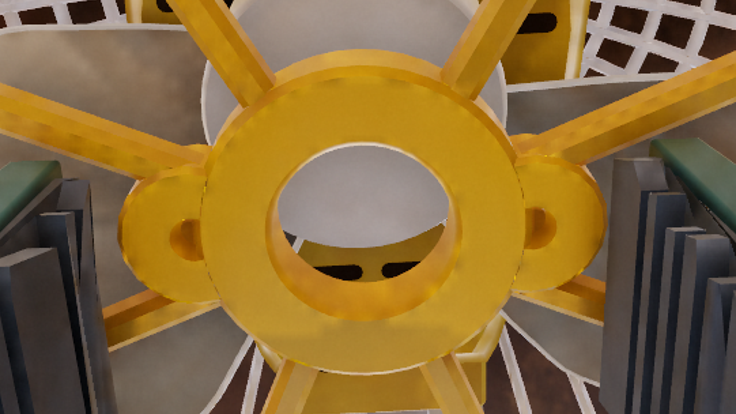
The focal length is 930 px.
Operator: Checking: how far is the point at 34,42 from my camera right now, in cm? A rough figure will do. Don't use digits.
Robot: Thirteen centimetres
Operator: Say the depth of the point at 709,409. (in cm) A rough figure will do. Don't use digits.
Robot: Five centimetres
Operator: Does the point at 227,109 or the point at 691,263 sit farther from the camera?
Robot: The point at 227,109
Operator: Depth check: is the point at 234,75 in front of the point at 121,3 from the camera's point of view?
Robot: Yep
Operator: Is distance camera to the point at 650,203 smaller than 10 centimetres?
Robot: Yep
Operator: The point at 650,203 from the point at 34,42, distance, in cm? A rough figure will do. Don't use digits.
Robot: Nine centimetres
